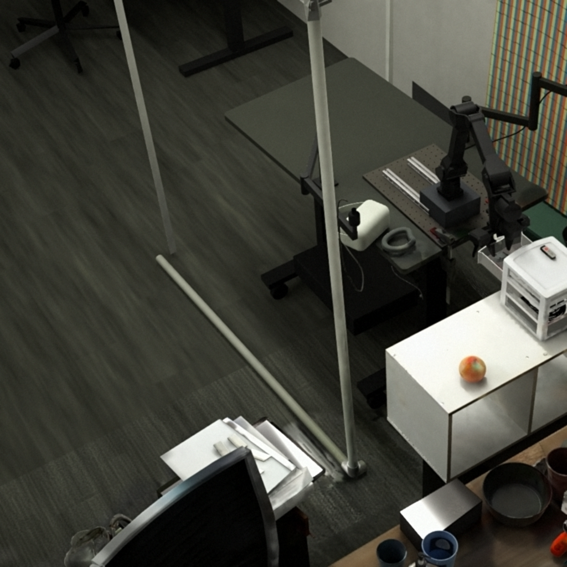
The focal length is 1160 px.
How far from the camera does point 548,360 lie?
3261mm

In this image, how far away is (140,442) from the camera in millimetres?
4235

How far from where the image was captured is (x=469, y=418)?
3506 mm

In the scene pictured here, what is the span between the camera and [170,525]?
2.742 m

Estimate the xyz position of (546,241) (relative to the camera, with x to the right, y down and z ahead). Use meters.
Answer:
(0.759, -0.122, 3.353)

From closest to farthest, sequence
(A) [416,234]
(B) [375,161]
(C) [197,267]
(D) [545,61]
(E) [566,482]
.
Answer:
(E) [566,482], (A) [416,234], (B) [375,161], (D) [545,61], (C) [197,267]

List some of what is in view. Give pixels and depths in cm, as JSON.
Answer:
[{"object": "peach", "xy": [470, 364], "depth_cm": 316.4}, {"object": "black pan", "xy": [519, 484], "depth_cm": 304.1}, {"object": "black box", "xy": [426, 516], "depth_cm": 290.6}, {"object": "dark navy cup", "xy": [391, 560], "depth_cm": 290.6}]

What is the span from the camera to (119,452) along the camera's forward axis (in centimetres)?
420.9

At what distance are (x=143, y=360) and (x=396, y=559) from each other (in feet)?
6.134

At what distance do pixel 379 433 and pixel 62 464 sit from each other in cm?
114.7

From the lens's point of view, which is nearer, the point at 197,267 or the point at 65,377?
the point at 65,377

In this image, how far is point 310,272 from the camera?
453.8 cm

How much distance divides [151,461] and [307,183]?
4.132ft

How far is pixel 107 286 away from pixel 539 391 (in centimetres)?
201.8

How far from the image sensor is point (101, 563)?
2608mm

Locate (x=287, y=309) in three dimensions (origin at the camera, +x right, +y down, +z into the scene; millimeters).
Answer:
(17, 106, 4676)

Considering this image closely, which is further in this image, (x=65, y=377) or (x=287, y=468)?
(x=65, y=377)

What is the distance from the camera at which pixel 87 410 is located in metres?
4.368
